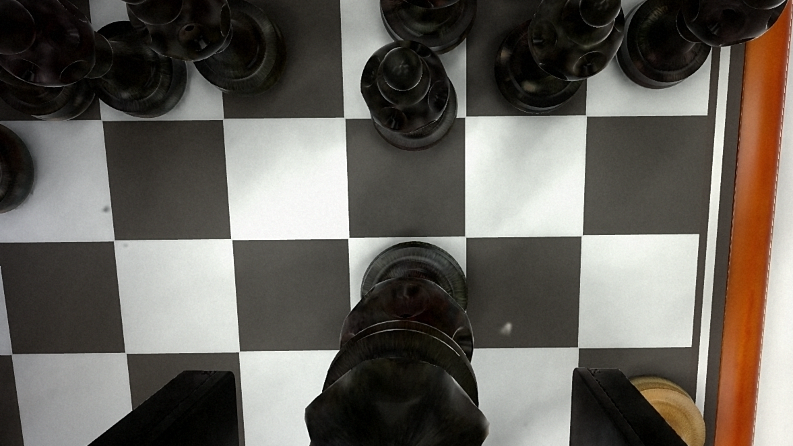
If you want to line up with the black pawn near (245,55), is it a left or a right move?
A: right B: left
B
If you want to line up with the spot at pixel (10,67), is it a left or a right move?
A: left B: right
A
What's the remaining forward stroke to the black pawn near (245,55)?
A: 0.06 m B: 0.08 m C: 0.12 m
B
Please give the horizontal and the vertical move that line up the jaws with the spot at pixel (409,64).
A: 0.00 m right / 0.06 m up B: 0.00 m right / 0.06 m down
A
What is the spot at pixel (440,48)'s position relative to the fingertips, in the tool frame?
A: 0.01 m right / 0.08 m down / 0.09 m forward B: 0.01 m right / 0.08 m up / 0.09 m forward
B
What is the depth gap between the gripper fingertips and the spot at pixel (409,64), along the approach direction only?
A: 0.03 m B: 0.11 m C: 0.04 m D: 0.07 m
A
Teleop check — nudging the hand 0.08 m forward, would it still be short of the spot at pixel (10,67)?
A: No B: Yes
A
Does the hand have to go higher or lower in its camera image to point at the black pawn near (245,55)?
A: down B: up
B
